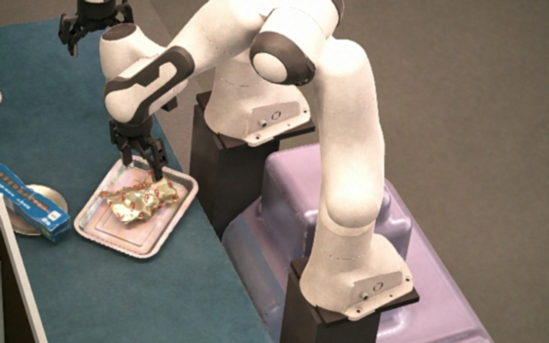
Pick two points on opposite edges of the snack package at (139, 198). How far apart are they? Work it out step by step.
Real span ≈ 7.7 cm
Edges: (133, 185), (149, 218)
Span in pixels = √((149 − 133)² + (218 − 185)²) = 37 px
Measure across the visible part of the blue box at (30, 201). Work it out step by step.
Real span ≈ 6.0 cm
Edges: (20, 216), (38, 192)
Span in pixels = √((38 − 20)² + (216 − 192)²) = 30 px
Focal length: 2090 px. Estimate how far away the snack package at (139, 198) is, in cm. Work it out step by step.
Distance = focal length × real span ÷ span in pixels = 2090 × 7.7 ÷ 37 = 434.9 cm
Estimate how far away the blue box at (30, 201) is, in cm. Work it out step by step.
Distance = focal length × real span ÷ span in pixels = 2090 × 6.0 ÷ 30 = 418.0 cm
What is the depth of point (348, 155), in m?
3.764
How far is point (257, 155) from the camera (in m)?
4.430
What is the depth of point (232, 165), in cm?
441.8
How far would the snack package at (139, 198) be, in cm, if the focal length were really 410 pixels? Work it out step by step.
Distance = focal length × real span ÷ span in pixels = 410 × 7.7 ÷ 37 = 85.3 cm
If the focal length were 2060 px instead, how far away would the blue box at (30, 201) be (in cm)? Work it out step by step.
Distance = focal length × real span ÷ span in pixels = 2060 × 6.0 ÷ 30 = 412.0 cm
